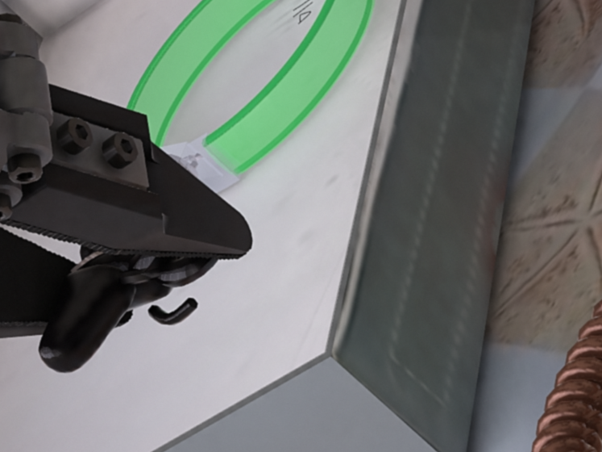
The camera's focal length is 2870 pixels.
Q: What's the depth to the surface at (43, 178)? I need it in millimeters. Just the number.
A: 460
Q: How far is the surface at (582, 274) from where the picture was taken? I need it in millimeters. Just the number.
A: 564
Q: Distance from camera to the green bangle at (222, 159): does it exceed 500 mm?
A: yes
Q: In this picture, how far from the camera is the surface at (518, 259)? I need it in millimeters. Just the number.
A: 586
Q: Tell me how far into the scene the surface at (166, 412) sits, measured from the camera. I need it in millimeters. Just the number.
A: 648
